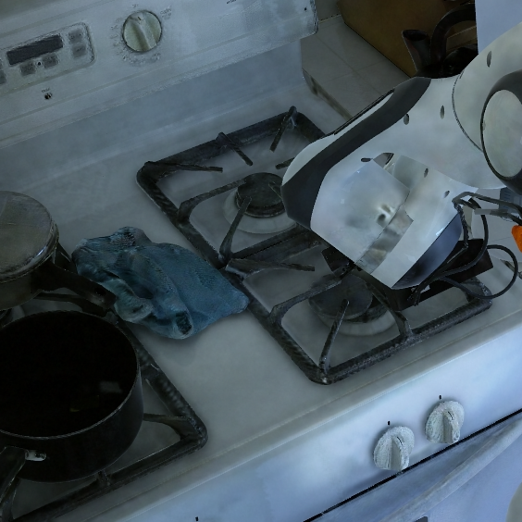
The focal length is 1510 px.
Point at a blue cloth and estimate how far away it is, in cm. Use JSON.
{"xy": [187, 302], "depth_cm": 180.9}
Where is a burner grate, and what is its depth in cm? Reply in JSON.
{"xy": [261, 313], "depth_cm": 181.8}
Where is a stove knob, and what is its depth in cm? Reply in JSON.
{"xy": [441, 429], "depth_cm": 179.3}
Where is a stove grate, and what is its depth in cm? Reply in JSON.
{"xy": [146, 176], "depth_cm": 200.5}
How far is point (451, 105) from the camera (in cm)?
133.5
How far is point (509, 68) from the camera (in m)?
1.26
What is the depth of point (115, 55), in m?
1.91
